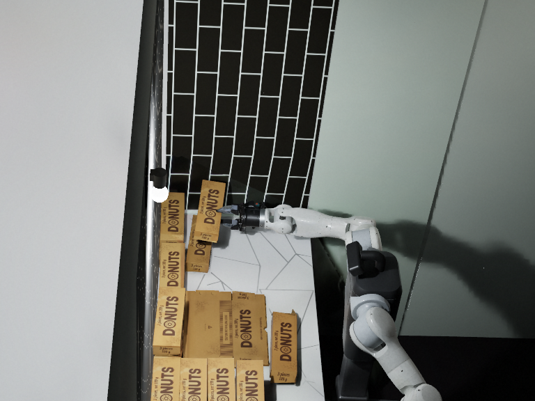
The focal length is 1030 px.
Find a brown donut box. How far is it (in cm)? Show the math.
Position in the image: (286, 344)
Opposite edges: (270, 346), (297, 347)
Span in the image = sqrt((297 - 270)^2 + (347 - 346)^2) = 27 px
True span ≈ 10.1 cm
Distance = focal length * true span / span in the image = 1030 * 10.1 / 27 = 385.3 cm
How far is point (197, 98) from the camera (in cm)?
397.3
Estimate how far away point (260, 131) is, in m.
4.09
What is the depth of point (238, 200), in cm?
436.2
